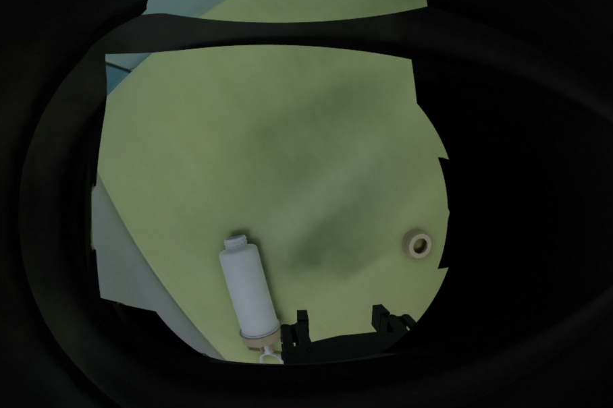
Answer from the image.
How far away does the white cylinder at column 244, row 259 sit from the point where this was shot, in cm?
24.9
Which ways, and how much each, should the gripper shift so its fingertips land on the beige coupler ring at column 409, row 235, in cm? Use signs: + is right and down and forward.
9.7, -5.8, 8.1
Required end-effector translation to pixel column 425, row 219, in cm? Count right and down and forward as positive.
12.0, -7.6, 8.4
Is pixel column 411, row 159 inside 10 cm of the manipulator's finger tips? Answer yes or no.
no
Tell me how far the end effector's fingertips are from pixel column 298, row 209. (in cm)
13.1
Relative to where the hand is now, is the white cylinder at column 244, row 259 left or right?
left
